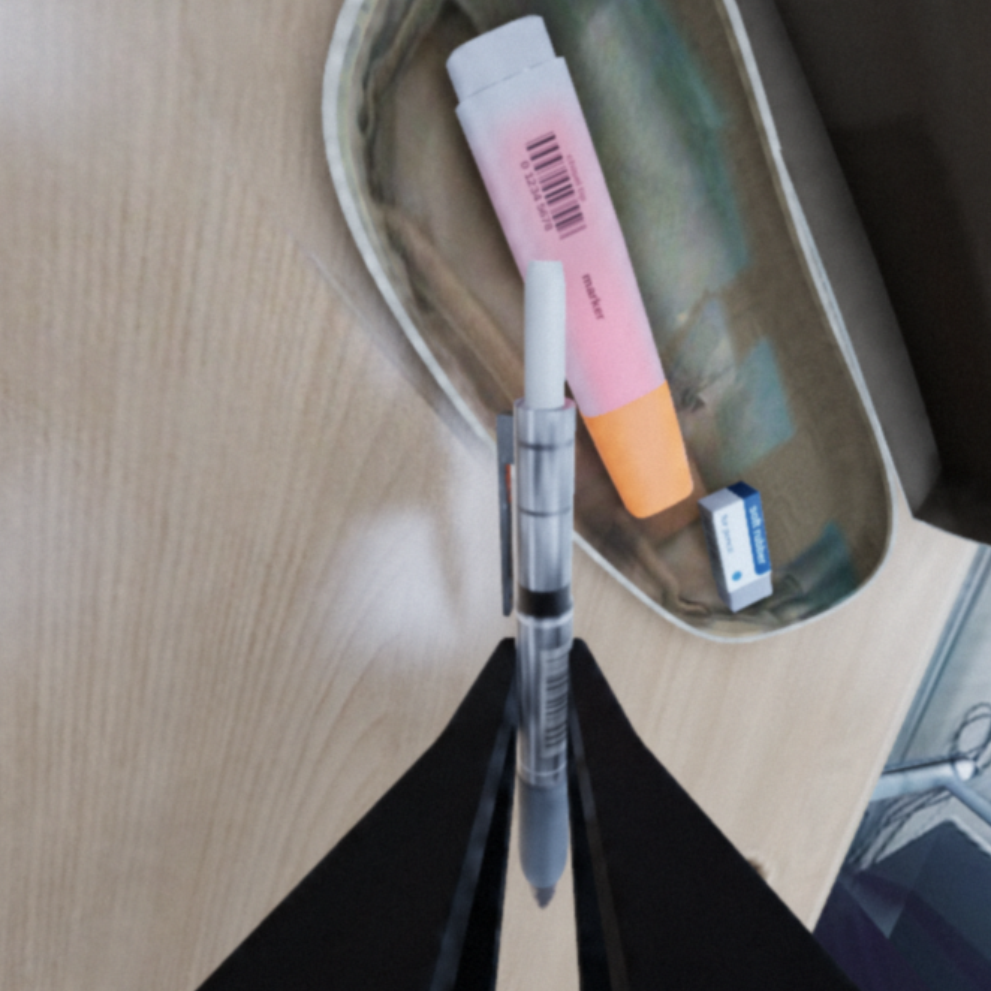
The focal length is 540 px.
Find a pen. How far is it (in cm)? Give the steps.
Pixel: (544, 683)
Edges: (501, 584), (571, 585)
Size in pixels = √((571 − 501)² + (585 − 584)²) = 70 px
True size ≈ 1.2 cm
Depth = focal length × true size ÷ size in pixels = 540 × 1.2 ÷ 70 = 9.3 cm
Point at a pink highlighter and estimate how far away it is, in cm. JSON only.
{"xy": [524, 136], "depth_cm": 11.3}
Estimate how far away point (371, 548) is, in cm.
15.3
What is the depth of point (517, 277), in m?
0.14
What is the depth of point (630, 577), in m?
0.18
